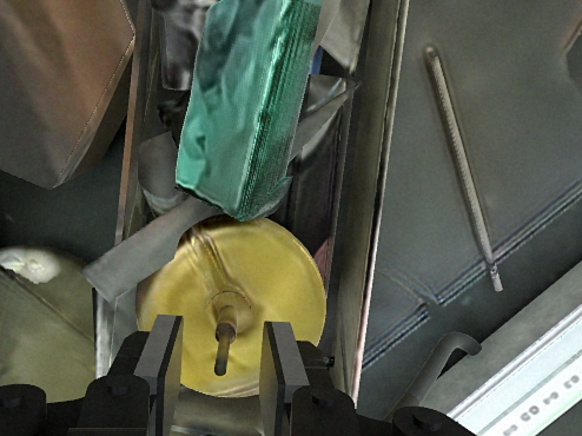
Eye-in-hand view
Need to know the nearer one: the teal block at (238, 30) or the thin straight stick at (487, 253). The teal block
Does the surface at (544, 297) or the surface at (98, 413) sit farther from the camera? The surface at (544, 297)
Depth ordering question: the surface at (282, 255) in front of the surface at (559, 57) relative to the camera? Yes
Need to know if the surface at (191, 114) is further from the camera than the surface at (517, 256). No
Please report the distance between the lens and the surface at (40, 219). Approximately 22.1cm
